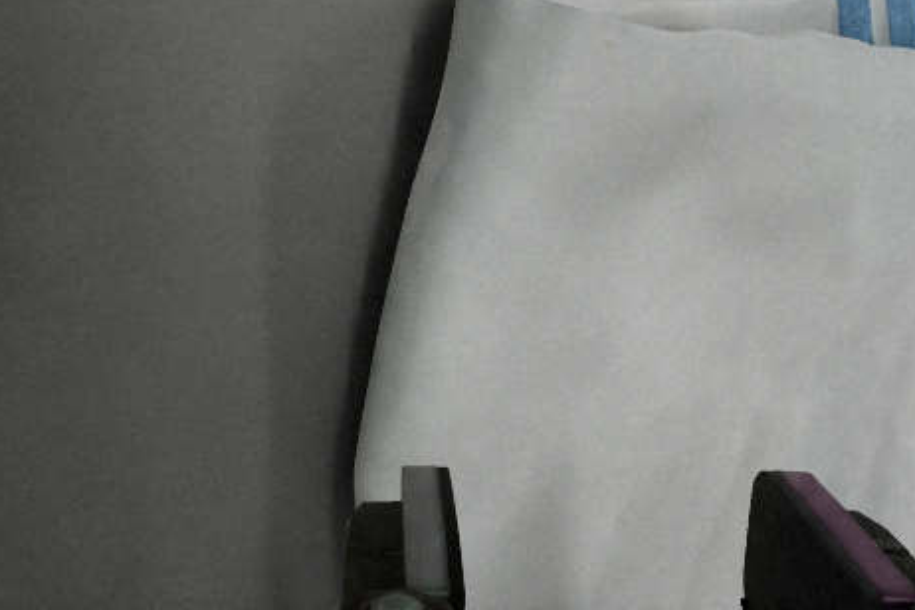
In this image, the surface at (912, 30) sits on the gripper's right.
For the fingertips to be even with the surface at (912, 30), the arm must advance 10 cm.
In the gripper's camera frame, the direction toward the surface at (912, 30) is up.
